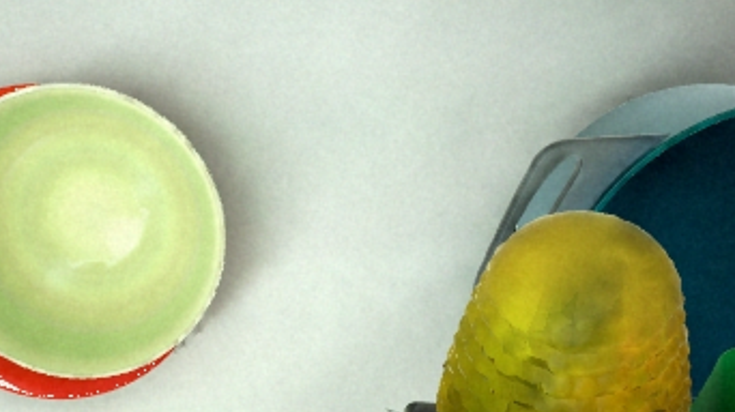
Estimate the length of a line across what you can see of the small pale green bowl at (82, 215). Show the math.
Physical span ≈ 8.1 cm
Edge pixels: (74, 83), (74, 377)
Apparent span = 377 − 83 = 294 px
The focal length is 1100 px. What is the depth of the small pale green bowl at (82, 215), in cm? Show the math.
Depth = focal length × physical span ÷ apparent span = 1100 × 8.1 ÷ 294 = 30.3 cm
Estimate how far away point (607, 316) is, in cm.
13.3
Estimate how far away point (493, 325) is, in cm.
14.1
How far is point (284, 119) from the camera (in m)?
0.33
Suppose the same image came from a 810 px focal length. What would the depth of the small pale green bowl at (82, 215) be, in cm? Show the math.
Depth = focal length × physical span ÷ apparent span = 810 × 8.1 ÷ 294 = 22.3 cm
